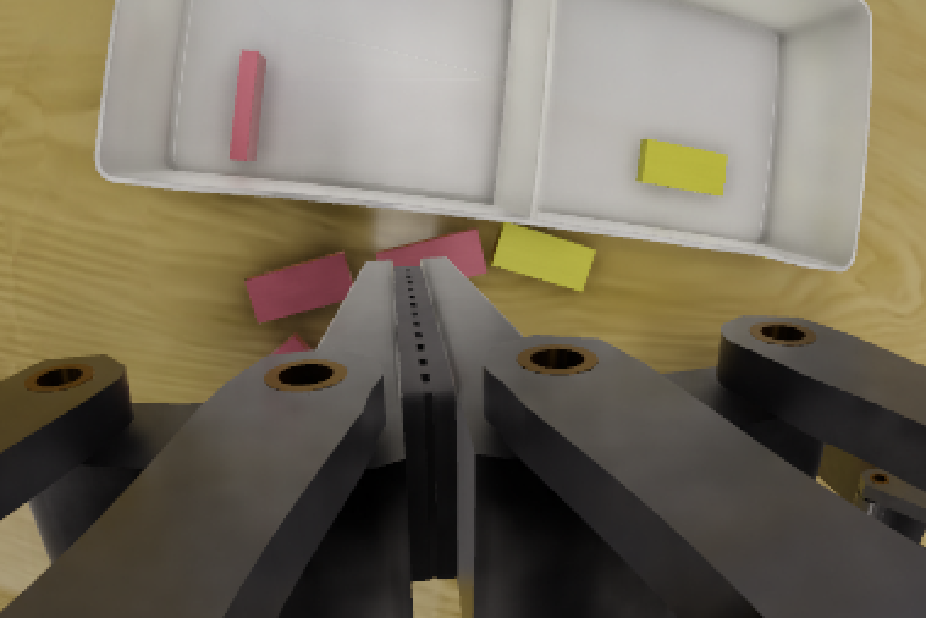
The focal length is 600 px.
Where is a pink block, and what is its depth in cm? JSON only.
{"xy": [331, 282], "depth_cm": 26.0}
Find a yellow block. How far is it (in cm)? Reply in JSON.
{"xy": [678, 169], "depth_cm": 25.5}
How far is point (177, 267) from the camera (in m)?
0.265
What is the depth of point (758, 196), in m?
0.265
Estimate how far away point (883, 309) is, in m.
0.281
